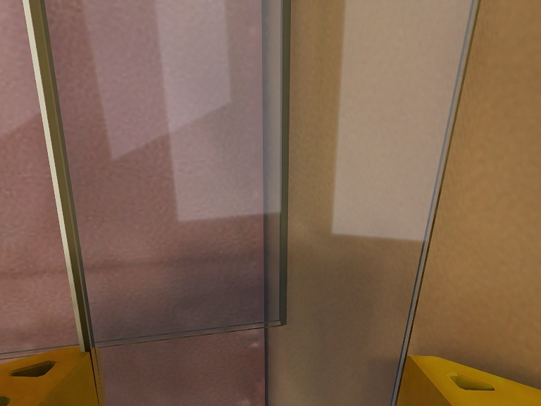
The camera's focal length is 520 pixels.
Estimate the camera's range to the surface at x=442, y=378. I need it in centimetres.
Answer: It's 8.2 cm away.
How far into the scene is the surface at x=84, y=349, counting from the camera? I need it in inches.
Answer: That's 3.4 in.
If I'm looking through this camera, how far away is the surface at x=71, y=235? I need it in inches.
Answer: 3.0 in.
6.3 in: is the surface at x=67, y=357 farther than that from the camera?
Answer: no
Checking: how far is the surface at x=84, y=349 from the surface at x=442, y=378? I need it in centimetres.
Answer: Just about 5.8 cm.
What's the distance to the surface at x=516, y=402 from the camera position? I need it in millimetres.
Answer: Roughly 75 mm from the viewpoint.
